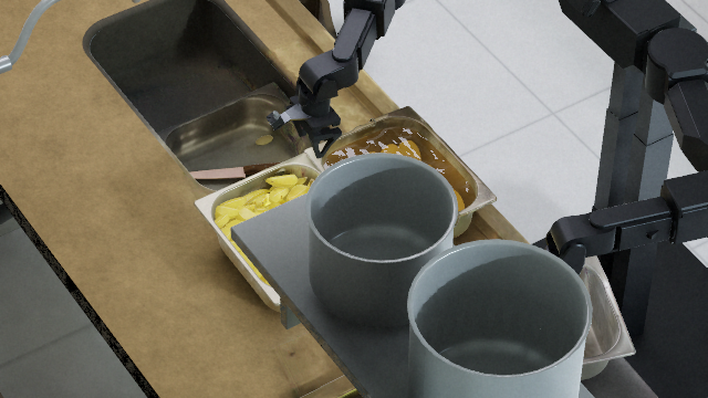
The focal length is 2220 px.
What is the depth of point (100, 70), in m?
4.885
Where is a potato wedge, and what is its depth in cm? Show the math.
Pixel: (276, 180)
Opposite edges: (266, 181), (297, 181)
Apparent size = 297 - 266 = 31 px
True size ≈ 6.3 cm
Depth = focal length · true size / apparent size = 2220 · 6.3 / 31 = 451.2 cm
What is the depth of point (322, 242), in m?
3.302
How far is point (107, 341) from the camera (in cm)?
441.9
